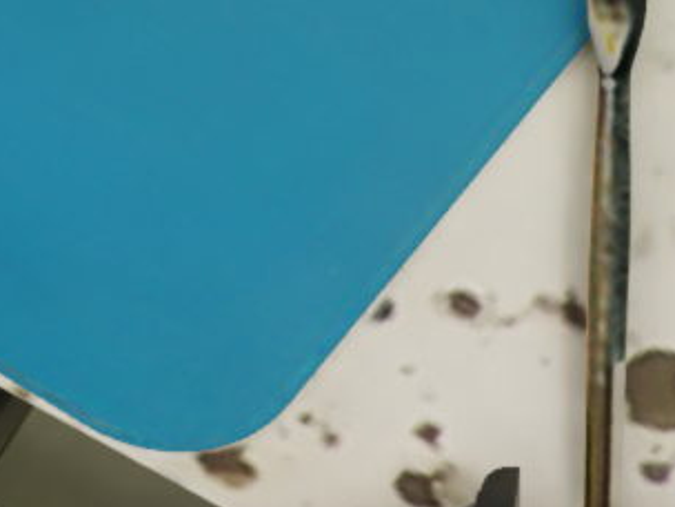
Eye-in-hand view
depth to the surface at (325, 12) ... 4.7 inches
the surface at (209, 252) depth ... 5.3 inches
the surface at (107, 339) camera distance ... 5.6 inches
the surface at (398, 163) z-depth ... 5.0 inches
lens-to-surface at (240, 325) distance ... 5.5 inches
spatial distance the surface at (209, 252) to the surface at (240, 54) ... 1.1 inches
the surface at (240, 325) / the surface at (107, 339) distance ... 0.7 inches
